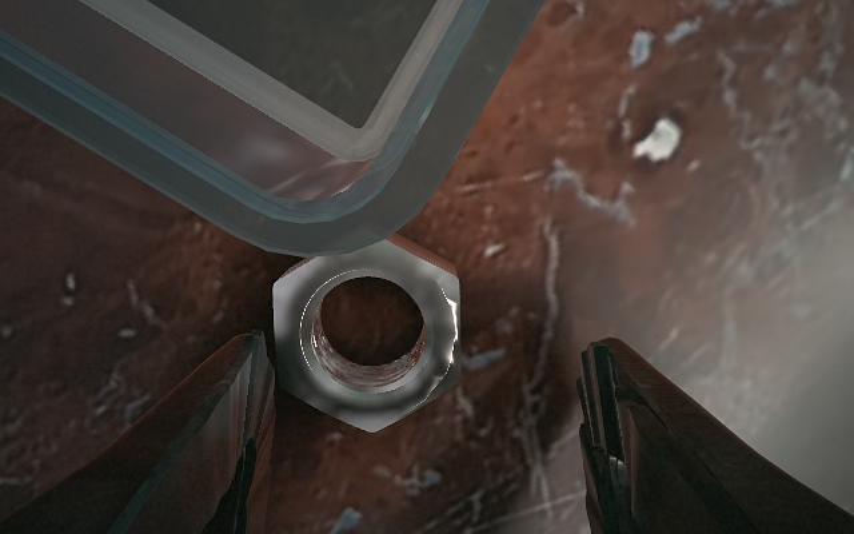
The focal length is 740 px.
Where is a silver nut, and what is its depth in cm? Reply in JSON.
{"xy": [382, 394], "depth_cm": 9.4}
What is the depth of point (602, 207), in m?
0.103
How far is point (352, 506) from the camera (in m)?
0.110
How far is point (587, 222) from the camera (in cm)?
10.3
